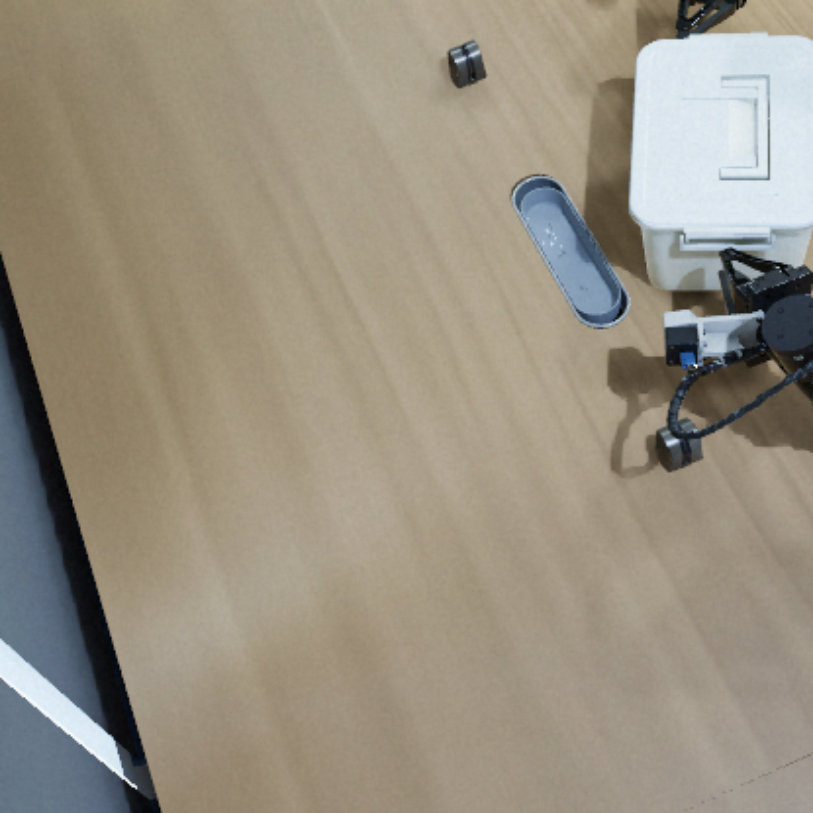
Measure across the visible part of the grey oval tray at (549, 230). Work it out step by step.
Actual span ≈ 6.6 cm
Edges: (546, 266), (595, 237)
Span in pixels = √((595 − 546)² + (266 − 237)²) = 57 px
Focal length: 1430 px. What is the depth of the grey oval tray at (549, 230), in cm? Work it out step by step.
Distance from the camera = focal length × actual span ÷ span in pixels = 1430 × 6.6 ÷ 57 = 165.6 cm
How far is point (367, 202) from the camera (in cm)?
173.0
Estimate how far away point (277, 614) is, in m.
1.49
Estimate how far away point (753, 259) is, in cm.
141.0
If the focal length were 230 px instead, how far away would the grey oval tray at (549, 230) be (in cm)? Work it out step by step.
Distance from the camera = focal length × actual span ÷ span in pixels = 230 × 6.6 ÷ 57 = 26.6 cm
